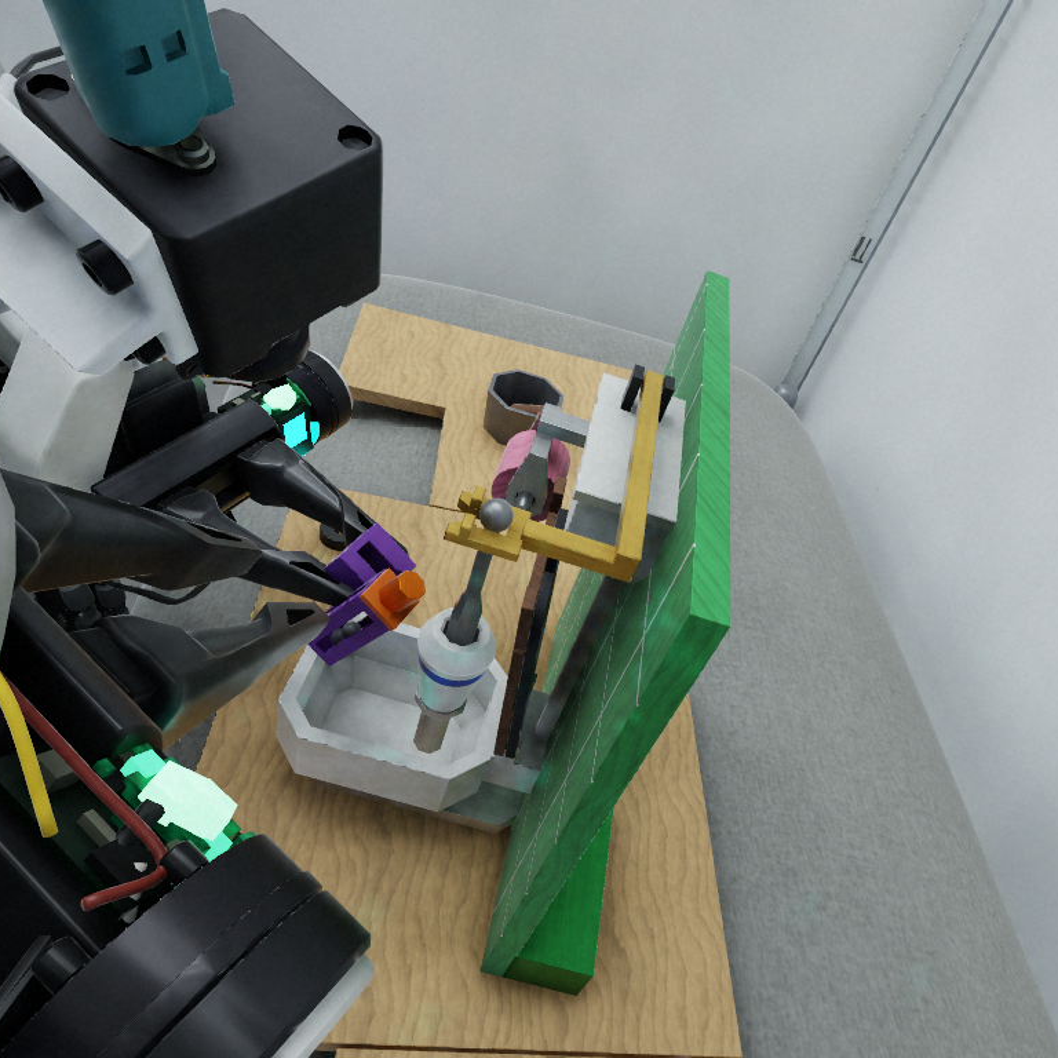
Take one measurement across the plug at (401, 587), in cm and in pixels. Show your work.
True size ≈ 1.9 cm
Endpoints: (375, 614), (416, 573)
Size in the image = sqrt((416 - 375)^2 + (614 - 573)^2) = 58 px
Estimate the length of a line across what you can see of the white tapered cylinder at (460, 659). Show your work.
True size ≈ 2.0 cm
Endpoints: (418, 659), (492, 659)
Size in the image = 492 - 418 = 74 px
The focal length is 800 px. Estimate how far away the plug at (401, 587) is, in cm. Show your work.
Distance from the camera = focal length * true size / size in the image = 800 * 1.9 / 58 = 26.2 cm
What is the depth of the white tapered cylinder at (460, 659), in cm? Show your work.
Distance from the camera = focal length * true size / size in the image = 800 * 2.0 / 74 = 21.6 cm
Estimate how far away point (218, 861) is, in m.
0.097
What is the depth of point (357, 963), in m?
0.102
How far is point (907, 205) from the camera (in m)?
0.986
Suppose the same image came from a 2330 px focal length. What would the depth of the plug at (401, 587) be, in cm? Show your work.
Distance from the camera = focal length * true size / size in the image = 2330 * 1.9 / 58 = 76.3 cm
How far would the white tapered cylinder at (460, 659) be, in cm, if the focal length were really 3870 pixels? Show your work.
Distance from the camera = focal length * true size / size in the image = 3870 * 2.0 / 74 = 104.6 cm
